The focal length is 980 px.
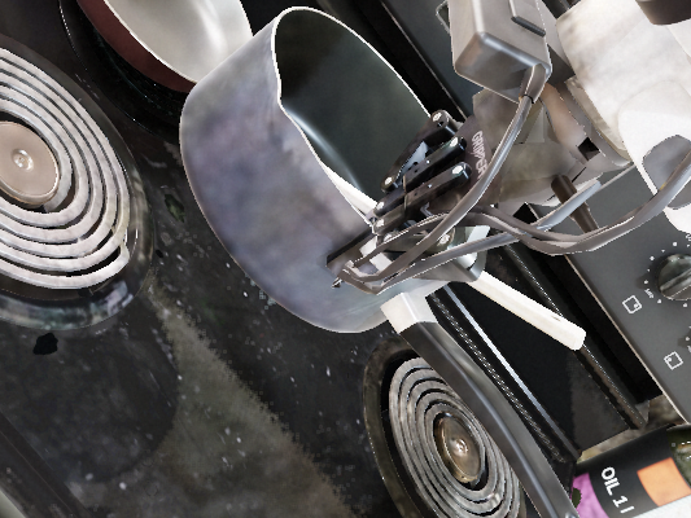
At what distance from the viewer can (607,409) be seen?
1075 millimetres

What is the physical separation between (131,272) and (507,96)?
358 millimetres

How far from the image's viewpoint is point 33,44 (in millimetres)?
738

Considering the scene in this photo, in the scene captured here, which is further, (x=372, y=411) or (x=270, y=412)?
(x=372, y=411)

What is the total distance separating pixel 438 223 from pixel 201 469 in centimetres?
31.0

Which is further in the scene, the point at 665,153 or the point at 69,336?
the point at 69,336

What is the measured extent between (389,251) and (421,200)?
0.107ft

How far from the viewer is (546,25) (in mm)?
469

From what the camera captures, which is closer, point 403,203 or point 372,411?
point 403,203

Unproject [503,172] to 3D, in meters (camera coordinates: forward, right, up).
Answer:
(0.491, 0.079, 0.043)

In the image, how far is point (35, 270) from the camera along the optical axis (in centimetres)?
67.8

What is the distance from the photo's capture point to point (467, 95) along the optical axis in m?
0.940

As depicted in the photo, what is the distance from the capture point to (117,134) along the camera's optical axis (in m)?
0.758

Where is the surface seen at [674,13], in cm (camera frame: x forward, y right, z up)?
(35.6, 11.9, 8.9)

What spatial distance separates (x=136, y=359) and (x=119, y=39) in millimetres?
252

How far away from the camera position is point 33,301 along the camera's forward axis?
0.607m

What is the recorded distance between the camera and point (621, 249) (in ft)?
3.161

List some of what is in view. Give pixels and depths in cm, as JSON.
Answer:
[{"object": "pot", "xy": [231, 115], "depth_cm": 58.0}, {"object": "wooden spoon", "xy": [573, 337], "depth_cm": 57.3}]
